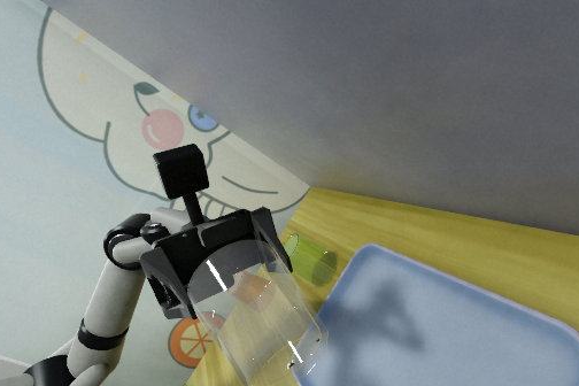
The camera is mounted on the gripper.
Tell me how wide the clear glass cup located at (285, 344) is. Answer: about 0.071 m
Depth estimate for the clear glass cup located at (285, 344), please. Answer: about 0.192 m
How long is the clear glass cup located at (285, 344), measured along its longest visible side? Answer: about 0.111 m
